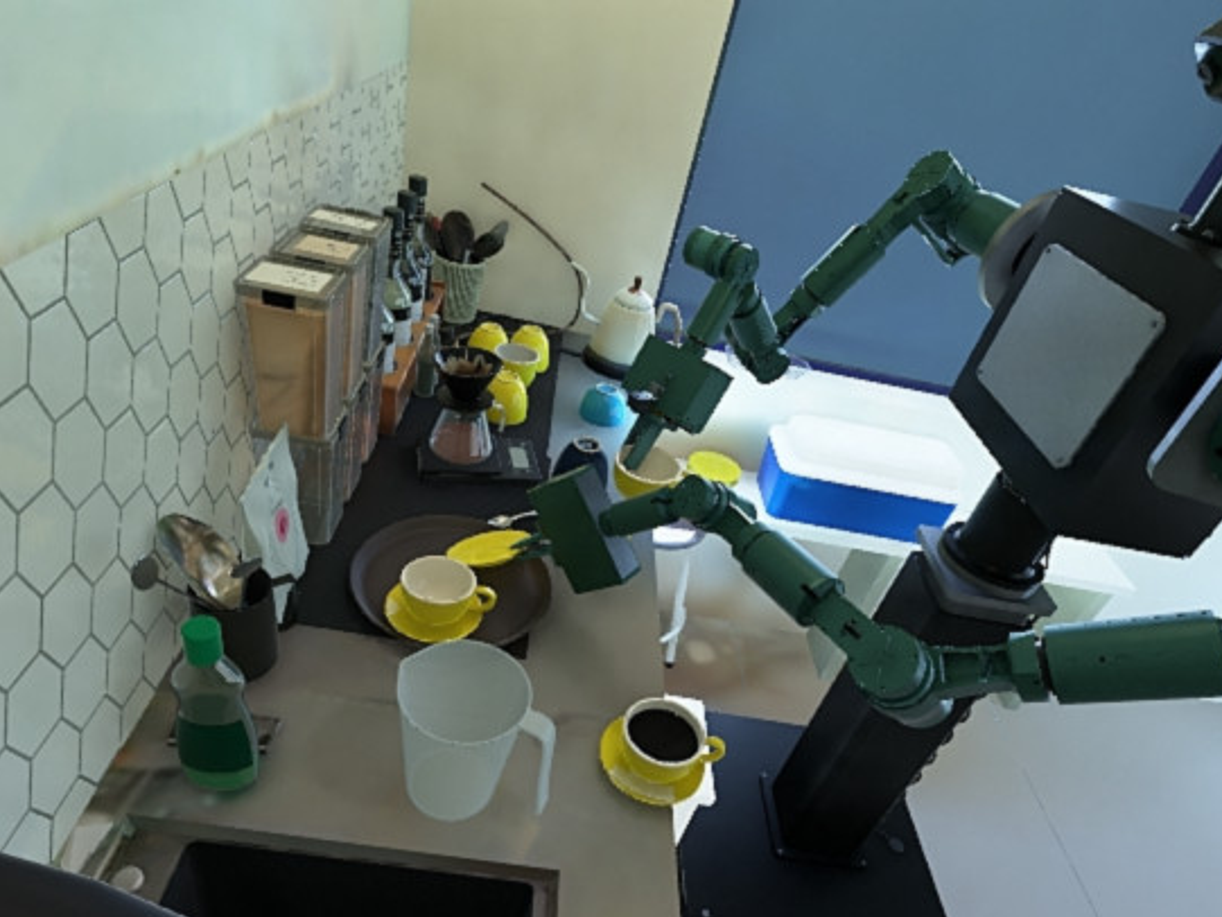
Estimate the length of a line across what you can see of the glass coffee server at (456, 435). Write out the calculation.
Physical size ~ 9.4 cm
Edge pixels: (431, 434), (489, 437)
Size in the image = sqrt((489 - 431)**2 + (437 - 434)**2) = 58 px
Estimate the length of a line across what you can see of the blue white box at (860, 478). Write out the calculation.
Physical size ~ 48.5 cm
Edge pixels: (761, 461), (961, 497)
Size in the image = sqrt((961 - 761)**2 + (497 - 461)**2) = 203 px
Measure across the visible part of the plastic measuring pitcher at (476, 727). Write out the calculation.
Physical size ~ 17.2 cm
Edge pixels: (470, 641), (483, 806)
Size in the image = sqrt((483 - 470)**2 + (806 - 641)**2) = 166 px
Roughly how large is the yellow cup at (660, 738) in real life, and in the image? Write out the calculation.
Physical size ~ 9.6 cm
Edge pixels: (630, 708), (691, 768)
Size in the image = sqrt((691 - 630)**2 + (768 - 708)**2) = 86 px
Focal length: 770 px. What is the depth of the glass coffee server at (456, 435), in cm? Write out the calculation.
Distance = focal length * physical size / size in the image = 770 * 9.4 / 58 = 124.8 cm
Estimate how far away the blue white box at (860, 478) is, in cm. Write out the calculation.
Distance = focal length * physical size / size in the image = 770 * 48.5 / 203 = 184.0 cm
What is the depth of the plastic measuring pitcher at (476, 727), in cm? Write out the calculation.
Distance = focal length * physical size / size in the image = 770 * 17.2 / 166 = 79.8 cm
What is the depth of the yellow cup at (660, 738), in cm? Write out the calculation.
Distance = focal length * physical size / size in the image = 770 * 9.6 / 86 = 86.0 cm
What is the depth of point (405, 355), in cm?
139.6
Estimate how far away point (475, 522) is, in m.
1.17
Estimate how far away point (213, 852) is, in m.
0.77
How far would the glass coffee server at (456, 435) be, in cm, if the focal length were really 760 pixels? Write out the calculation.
Distance = focal length * physical size / size in the image = 760 * 9.4 / 58 = 123.2 cm
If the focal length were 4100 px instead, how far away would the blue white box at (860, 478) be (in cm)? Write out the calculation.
Distance = focal length * physical size / size in the image = 4100 * 48.5 / 203 = 979.6 cm
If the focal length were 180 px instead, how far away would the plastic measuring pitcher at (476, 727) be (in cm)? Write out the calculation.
Distance = focal length * physical size / size in the image = 180 * 17.2 / 166 = 18.7 cm
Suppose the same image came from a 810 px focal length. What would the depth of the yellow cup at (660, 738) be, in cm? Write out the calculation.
Distance = focal length * physical size / size in the image = 810 * 9.6 / 86 = 90.4 cm
